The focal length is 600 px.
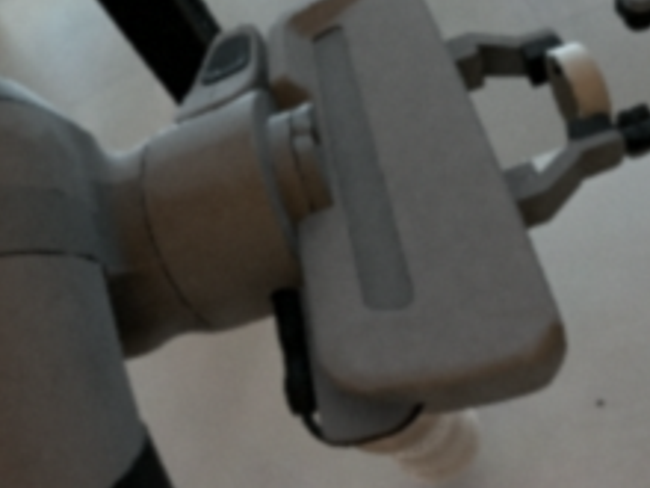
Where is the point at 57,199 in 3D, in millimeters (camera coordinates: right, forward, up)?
(-79, 165, 12)

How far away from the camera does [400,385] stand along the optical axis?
16.7 centimetres

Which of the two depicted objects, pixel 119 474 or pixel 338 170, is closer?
pixel 119 474

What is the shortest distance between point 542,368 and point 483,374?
0.059 ft

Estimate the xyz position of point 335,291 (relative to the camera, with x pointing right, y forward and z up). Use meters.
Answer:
(0.003, 0.188, -0.015)

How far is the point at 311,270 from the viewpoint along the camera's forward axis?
0.196m

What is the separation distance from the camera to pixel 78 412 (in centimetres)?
14.5

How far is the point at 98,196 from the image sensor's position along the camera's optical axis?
20.2cm

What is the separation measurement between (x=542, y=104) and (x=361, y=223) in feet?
4.506

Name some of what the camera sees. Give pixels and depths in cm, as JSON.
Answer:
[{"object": "white bottle cap", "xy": [577, 75], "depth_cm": 19.4}]

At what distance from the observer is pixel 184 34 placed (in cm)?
38.9

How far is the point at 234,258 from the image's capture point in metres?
0.204

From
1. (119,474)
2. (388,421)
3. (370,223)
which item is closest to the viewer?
(119,474)

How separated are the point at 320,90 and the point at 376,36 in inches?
1.36

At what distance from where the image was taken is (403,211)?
194 mm

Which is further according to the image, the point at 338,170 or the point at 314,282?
the point at 338,170

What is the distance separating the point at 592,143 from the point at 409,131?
65mm

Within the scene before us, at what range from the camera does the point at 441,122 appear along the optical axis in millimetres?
206
